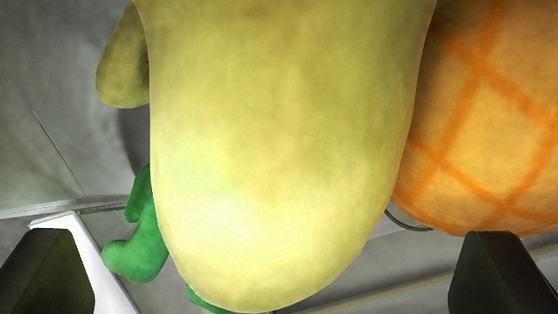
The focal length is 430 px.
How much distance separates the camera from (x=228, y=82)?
0.212 feet

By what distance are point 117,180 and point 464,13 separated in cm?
14.9

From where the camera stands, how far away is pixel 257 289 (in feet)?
0.273

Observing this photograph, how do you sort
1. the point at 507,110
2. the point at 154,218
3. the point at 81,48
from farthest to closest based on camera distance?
the point at 81,48, the point at 154,218, the point at 507,110

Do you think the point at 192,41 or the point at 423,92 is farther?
the point at 423,92

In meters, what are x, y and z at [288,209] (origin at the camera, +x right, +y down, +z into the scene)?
(0.002, 0.009, 0.071)

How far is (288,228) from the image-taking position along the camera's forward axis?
0.238 ft

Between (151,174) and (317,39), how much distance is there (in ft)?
0.137

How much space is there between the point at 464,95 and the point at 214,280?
64 mm

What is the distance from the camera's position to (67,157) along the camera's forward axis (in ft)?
0.485

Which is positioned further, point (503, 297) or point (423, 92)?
point (423, 92)

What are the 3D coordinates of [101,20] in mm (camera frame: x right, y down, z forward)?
(-86, -66, 206)

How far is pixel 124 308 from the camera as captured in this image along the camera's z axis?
0.446ft

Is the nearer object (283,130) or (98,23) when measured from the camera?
(283,130)

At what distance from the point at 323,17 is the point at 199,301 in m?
0.096

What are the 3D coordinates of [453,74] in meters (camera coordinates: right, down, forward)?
(0.037, -0.018, 0.091)

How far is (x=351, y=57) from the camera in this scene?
66 millimetres

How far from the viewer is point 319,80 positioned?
65 millimetres

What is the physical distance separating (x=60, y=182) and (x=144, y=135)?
0.326ft

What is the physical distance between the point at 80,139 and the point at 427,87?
0.135 m

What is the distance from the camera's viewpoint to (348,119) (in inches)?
2.69

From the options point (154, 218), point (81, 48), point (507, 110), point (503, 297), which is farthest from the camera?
point (81, 48)

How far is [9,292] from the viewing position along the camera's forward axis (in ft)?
0.198
